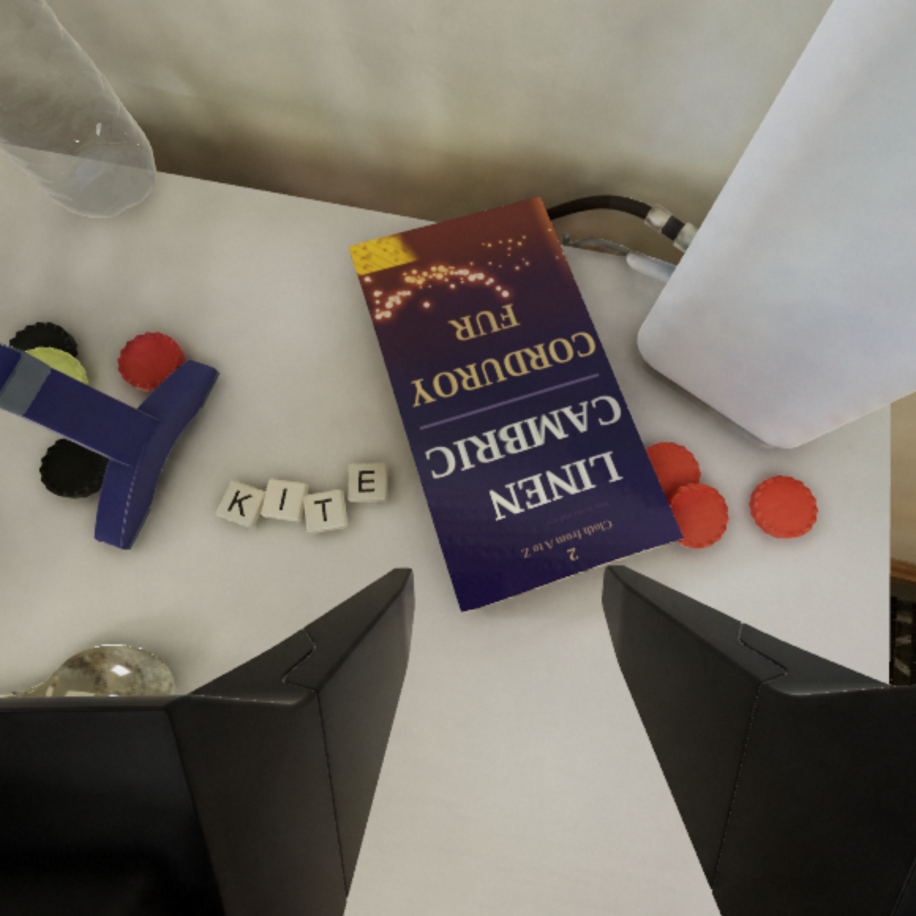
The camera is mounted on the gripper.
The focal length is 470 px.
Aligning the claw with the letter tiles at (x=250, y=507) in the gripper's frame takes 11.8cm to the left and 2.4cm down.
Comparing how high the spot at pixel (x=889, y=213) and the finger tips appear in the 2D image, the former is higher.
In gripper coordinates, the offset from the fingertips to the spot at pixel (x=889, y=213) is 10.4cm to the right, 8.7cm up and 4.6cm forward.
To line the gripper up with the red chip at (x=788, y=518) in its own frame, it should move 15.0cm to the right and 3.1cm down.
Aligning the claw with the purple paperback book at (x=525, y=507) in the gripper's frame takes 1.5cm to the right and 1.7cm down.
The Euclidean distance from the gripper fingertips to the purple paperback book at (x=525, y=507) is 10.3cm.
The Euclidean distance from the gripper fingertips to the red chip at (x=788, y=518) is 19.5cm.
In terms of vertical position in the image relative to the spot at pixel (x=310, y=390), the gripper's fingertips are further down.
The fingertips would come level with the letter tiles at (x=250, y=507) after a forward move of 12.3cm.
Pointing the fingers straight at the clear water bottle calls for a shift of 19.4cm to the left and 17.3cm up.
